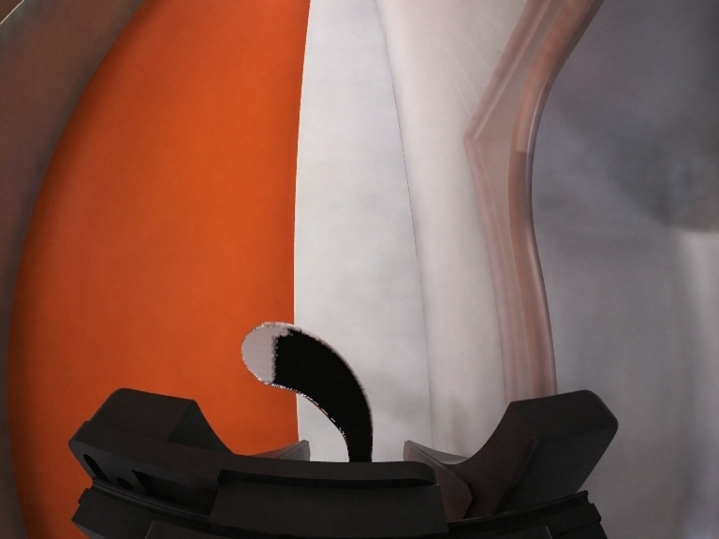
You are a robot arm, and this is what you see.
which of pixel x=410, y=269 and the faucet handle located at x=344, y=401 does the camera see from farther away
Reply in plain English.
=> Pixel x=410, y=269 is deeper.
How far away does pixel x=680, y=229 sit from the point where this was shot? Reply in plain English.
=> It's about 105 mm away.
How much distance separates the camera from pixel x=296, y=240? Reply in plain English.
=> Maybe 270 mm.
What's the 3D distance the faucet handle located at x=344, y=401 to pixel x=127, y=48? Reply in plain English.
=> About 623 mm apart.
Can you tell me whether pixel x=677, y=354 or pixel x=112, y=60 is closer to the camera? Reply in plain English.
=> Pixel x=677, y=354, I think.
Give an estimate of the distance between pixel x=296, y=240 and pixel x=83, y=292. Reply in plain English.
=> Best guess: 236 mm.
